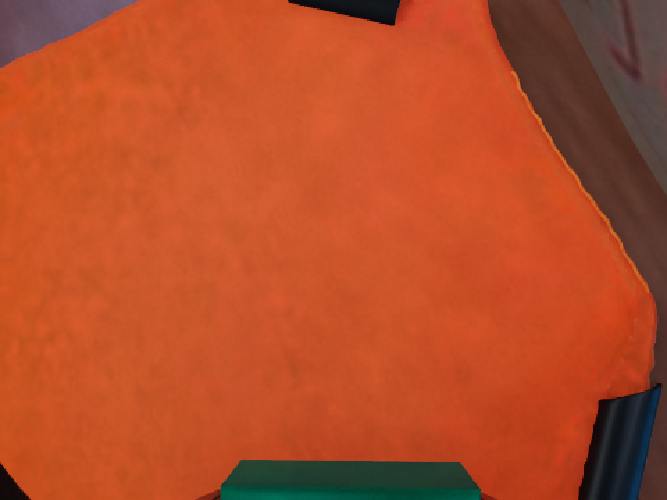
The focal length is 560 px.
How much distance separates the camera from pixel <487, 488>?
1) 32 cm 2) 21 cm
2) 21 cm
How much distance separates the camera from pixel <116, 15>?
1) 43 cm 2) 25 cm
2) 25 cm
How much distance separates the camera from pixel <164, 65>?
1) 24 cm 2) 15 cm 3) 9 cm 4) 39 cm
1) 24 cm
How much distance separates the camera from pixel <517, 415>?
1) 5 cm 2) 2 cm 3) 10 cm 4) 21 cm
4) 21 cm
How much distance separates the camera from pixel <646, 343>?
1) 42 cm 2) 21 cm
2) 21 cm
